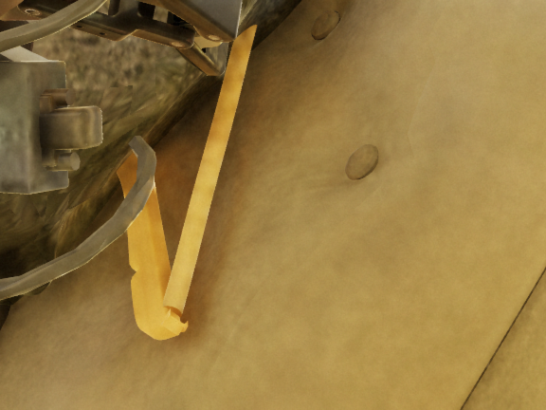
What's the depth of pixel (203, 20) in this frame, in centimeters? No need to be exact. 53 cm
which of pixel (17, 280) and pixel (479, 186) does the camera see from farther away pixel (479, 186)
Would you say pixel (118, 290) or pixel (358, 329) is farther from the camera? pixel (118, 290)
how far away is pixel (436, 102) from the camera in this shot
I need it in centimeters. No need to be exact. 70 cm
